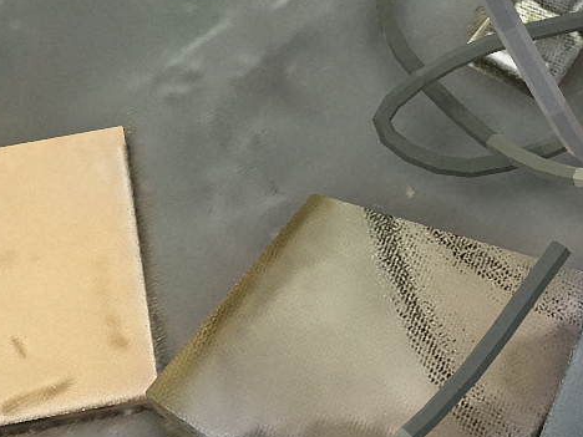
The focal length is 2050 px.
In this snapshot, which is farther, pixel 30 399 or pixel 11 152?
pixel 11 152

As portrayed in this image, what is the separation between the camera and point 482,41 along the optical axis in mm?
656

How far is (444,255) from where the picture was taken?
653 mm

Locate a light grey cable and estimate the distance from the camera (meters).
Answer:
(523,56), 0.467 meters

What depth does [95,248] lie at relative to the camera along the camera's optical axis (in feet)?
2.201

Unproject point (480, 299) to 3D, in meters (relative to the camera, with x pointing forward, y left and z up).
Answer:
(0.646, -0.059, -0.025)

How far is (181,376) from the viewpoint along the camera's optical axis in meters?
0.640

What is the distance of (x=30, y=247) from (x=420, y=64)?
0.143m

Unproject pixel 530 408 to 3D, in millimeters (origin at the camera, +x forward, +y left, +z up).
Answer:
(629, -73, -58)

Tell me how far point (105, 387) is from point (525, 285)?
0.476ft

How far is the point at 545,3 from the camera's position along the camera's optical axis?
0.695 metres

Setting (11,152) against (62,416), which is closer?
(62,416)

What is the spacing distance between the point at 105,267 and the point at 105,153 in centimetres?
4.2

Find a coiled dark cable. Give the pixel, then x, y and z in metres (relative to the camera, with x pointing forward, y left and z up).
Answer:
[407, 59], at (0.688, -0.039, 0.053)

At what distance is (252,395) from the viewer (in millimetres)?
636

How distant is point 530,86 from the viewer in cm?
47.9

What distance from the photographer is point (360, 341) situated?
0.642m

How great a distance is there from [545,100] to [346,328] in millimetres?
179
